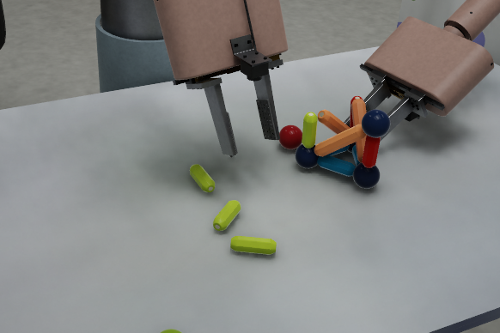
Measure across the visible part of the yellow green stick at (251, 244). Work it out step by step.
Actual size ≈ 5.0 cm
Edge pixels: (230, 242), (275, 247)
Apparent size = √((275 - 230)² + (247 - 242)²) = 45 px
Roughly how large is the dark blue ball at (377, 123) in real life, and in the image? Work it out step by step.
Actual size ≈ 3.4 cm
Edge pixels: (361, 123), (390, 123)
Apparent size = 390 - 361 = 29 px
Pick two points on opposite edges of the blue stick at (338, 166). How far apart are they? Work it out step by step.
Actual size ≈ 4.9 cm
Edge pixels: (318, 159), (353, 171)
Apparent size = √((353 - 318)² + (171 - 159)²) = 37 px
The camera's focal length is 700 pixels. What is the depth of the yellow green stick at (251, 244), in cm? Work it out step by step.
Depth = focal length × actual size / apparent size = 700 × 5.0 / 45 = 77.8 cm
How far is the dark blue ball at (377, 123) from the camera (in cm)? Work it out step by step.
Depth = focal length × actual size / apparent size = 700 × 3.4 / 29 = 82.1 cm
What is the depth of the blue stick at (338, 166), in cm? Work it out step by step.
Depth = focal length × actual size / apparent size = 700 × 4.9 / 37 = 92.7 cm
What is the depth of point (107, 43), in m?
1.139
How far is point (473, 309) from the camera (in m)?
0.725
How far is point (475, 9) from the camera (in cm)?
97.4
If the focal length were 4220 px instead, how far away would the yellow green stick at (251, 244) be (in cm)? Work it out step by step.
Depth = focal length × actual size / apparent size = 4220 × 5.0 / 45 = 468.9 cm
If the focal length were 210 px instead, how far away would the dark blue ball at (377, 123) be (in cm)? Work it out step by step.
Depth = focal length × actual size / apparent size = 210 × 3.4 / 29 = 24.6 cm
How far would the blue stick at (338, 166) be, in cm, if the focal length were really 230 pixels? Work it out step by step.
Depth = focal length × actual size / apparent size = 230 × 4.9 / 37 = 30.5 cm
